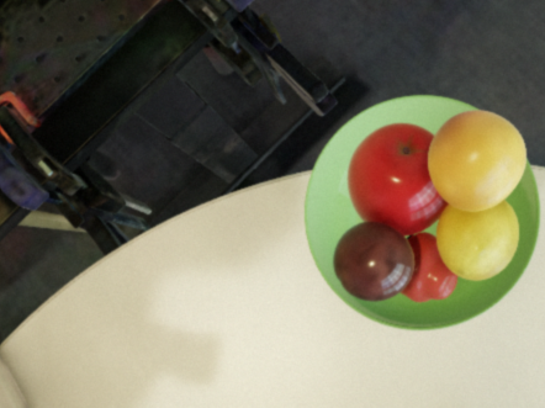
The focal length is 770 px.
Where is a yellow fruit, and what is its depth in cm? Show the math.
Position in the image: (495, 247)
Edges: (436, 245), (518, 237)
Size in pixels = √((518 − 436)² + (245 − 237)²) = 82 px
Physical size ≈ 5.4 cm
Distance = focal length × physical size / size in pixels = 770 × 5.4 / 82 = 50.7 cm
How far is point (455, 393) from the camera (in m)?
0.564
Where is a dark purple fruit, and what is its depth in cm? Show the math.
Position in the image: (379, 257)
Edges: (344, 233), (401, 290)
Size in pixels = √((401 − 344)² + (290 − 233)²) = 81 px
Physical size ≈ 5.3 cm
Distance = focal length × physical size / size in pixels = 770 × 5.3 / 81 = 50.4 cm
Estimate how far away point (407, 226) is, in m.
0.520
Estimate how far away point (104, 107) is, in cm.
66.9
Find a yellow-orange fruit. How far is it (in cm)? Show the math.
Position in the image: (463, 147)
Edges: (440, 195), (511, 124)
Size in pixels = √((511 − 440)² + (195 − 124)²) = 100 px
Physical size ≈ 6.1 cm
Distance = focal length × physical size / size in pixels = 770 × 6.1 / 100 = 47.0 cm
